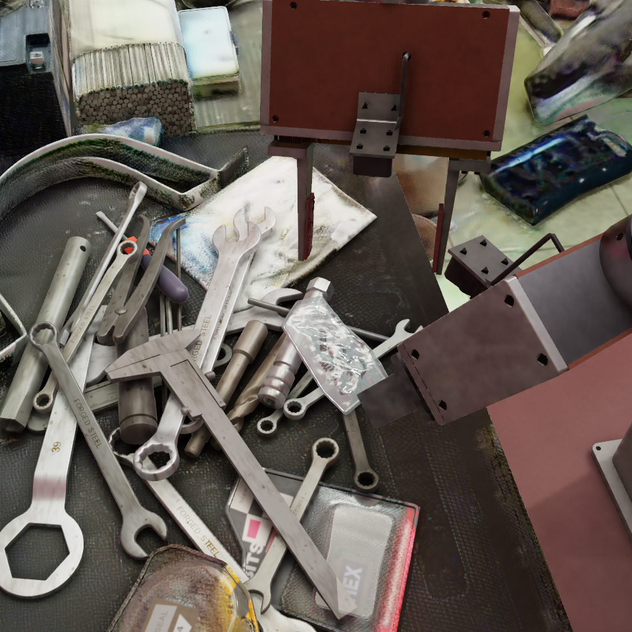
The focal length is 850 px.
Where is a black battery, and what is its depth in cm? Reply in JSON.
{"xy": [22, 45], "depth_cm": 75.4}
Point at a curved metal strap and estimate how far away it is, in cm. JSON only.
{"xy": [71, 154], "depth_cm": 78.3}
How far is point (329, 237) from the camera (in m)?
0.725
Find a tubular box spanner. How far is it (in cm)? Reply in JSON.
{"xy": [18, 419], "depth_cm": 60.4}
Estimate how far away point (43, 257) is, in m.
0.729
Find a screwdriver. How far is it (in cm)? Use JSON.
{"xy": [169, 282], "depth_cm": 67.0}
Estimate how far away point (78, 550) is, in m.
0.552
